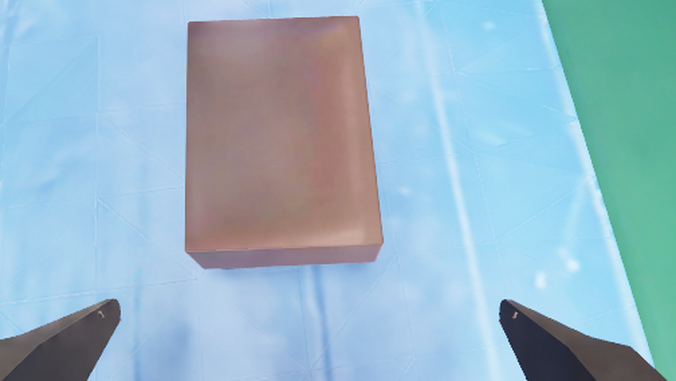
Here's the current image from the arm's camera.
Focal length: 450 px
Prompt: distance from camera to the sanding sponge near (248, 169) in centimetres? A rough figure will do. Tell me briefly.
Response: Maybe 18 cm.

Prompt: I'd like to know the distance between the sanding sponge near (248, 169) and pixel (337, 172). In centimetres, please. A rough figure will do. Tell me briefly.
Response: Around 4 cm.

Prompt: Estimate the real-world distance between pixel (38, 146) and pixel (67, 368). In centimetres, please. A rough figure will do. Tell me briefly.
Response: Somewhere around 19 cm.

Prompt: Guess how far pixel (431, 313) is from the lens. In centimetres, please. A rough figure will do. Tell me briefly.
Response: Somewhere near 21 cm.

Prompt: If I drew a straight line from pixel (431, 313) to pixel (511, 317), how long would it be in centimetres? A rough figure will do. Tell me briefly.
Response: 11 cm

Prompt: is the camera less than 39 cm away from pixel (289, 71)
Response: Yes

Prompt: Depth to pixel (38, 146), please. In centimetres, please. A rough figure will do. Tell me briefly.
Response: Maybe 24 cm.

